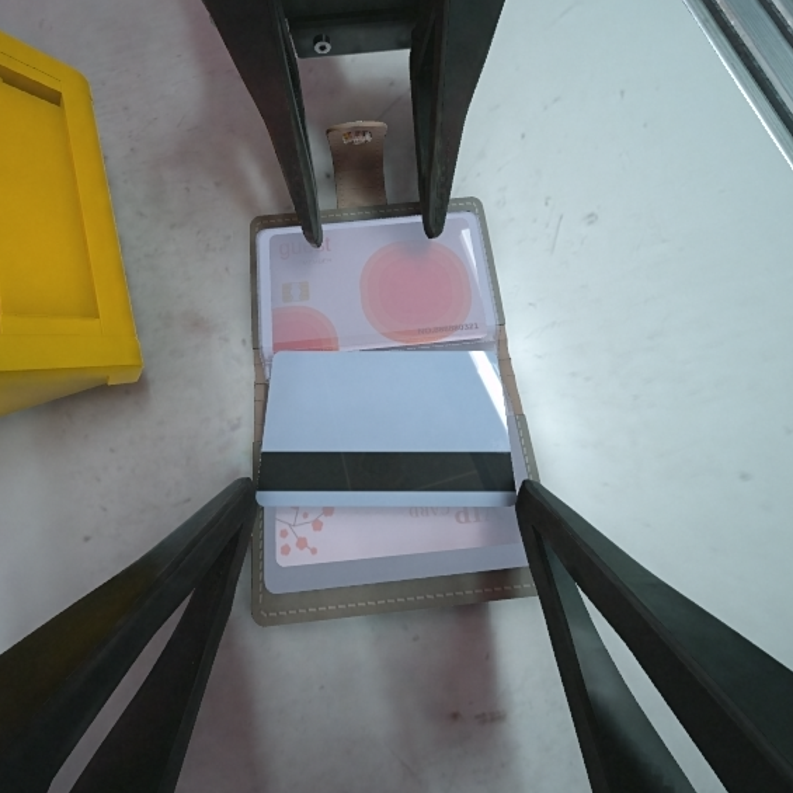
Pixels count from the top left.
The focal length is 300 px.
What's the real length of the light grey card at 354,414, longest dimension?
[1] 124 millimeters
[2] 86 millimeters
[2] 86 millimeters
Before I do anything, I need to know how wide the light grey card at 354,414 is.
[1] 17 millimeters
[2] 97 millimeters
[3] 30 millimeters
[4] 54 millimeters
[4] 54 millimeters
How far away from the viewer does the light grey card at 354,414 sit?
[1] 409 millimeters
[2] 107 millimeters
[3] 210 millimeters
[4] 799 millimeters
[2] 107 millimeters
